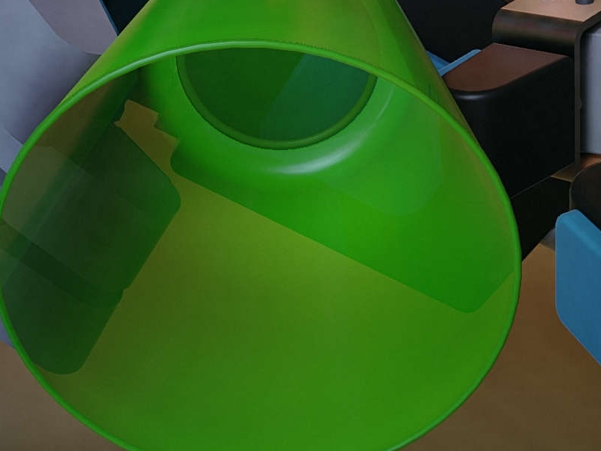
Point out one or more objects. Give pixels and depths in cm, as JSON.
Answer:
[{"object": "green plastic cup", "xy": [355, 225], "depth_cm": 23.2}]

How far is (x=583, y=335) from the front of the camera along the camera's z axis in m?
0.172

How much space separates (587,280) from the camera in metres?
0.164

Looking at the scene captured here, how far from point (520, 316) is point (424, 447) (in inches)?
6.45

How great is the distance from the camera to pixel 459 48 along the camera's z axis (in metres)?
0.314

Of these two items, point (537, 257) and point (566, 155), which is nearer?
point (566, 155)

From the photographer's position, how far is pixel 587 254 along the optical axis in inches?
6.36

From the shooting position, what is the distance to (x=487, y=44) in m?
0.312

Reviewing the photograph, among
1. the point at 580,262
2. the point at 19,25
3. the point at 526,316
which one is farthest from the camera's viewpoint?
the point at 526,316

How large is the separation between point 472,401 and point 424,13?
0.311 m

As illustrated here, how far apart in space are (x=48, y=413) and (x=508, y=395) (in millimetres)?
266

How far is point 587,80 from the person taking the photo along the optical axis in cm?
22.6

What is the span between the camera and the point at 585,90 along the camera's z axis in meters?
0.227

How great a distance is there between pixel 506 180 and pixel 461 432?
14.02 inches

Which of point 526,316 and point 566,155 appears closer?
point 566,155

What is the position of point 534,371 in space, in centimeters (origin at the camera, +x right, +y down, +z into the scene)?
(13.1, 8.1, 62.9)

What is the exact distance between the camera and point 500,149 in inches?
8.31

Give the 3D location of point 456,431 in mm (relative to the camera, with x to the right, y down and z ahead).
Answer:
(76, 100, 550)
